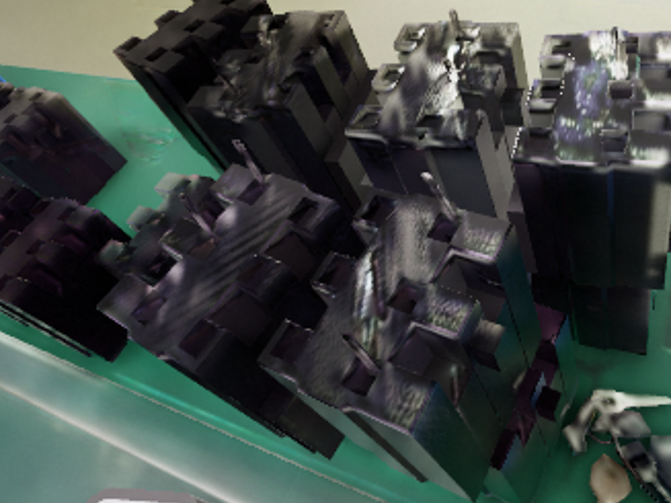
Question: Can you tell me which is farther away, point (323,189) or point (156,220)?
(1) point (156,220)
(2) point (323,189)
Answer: 1

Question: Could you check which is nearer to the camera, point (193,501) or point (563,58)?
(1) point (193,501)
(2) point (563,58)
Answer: 1

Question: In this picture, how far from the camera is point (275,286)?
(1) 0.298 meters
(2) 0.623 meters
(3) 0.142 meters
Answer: 1

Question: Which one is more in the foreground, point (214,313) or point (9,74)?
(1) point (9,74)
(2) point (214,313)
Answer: 2

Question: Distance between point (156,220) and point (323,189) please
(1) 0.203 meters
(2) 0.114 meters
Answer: 1

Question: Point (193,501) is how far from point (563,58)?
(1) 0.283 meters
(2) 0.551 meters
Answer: 1

